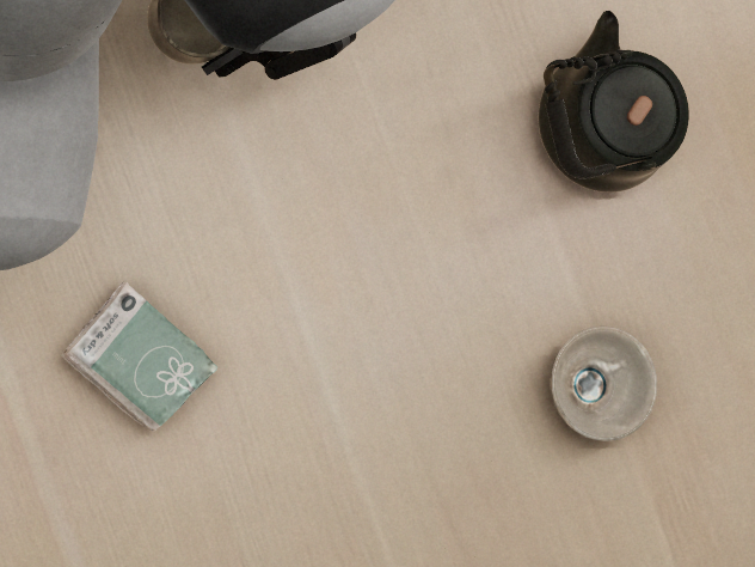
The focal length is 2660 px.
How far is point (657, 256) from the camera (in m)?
1.817
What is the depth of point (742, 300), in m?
1.835
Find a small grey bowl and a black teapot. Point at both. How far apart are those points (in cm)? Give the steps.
Small grey bowl: at (600, 404), depth ≈ 178.1 cm
Black teapot: at (600, 163), depth ≈ 174.8 cm
Gap across the image ≈ 16.2 cm
Depth gap = 178.1 − 174.8 = 3.3 cm
Distance = √(gap across the image² + depth gap²) = √(16.2² + 3.3²) = 16.5 cm
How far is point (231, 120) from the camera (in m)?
1.726
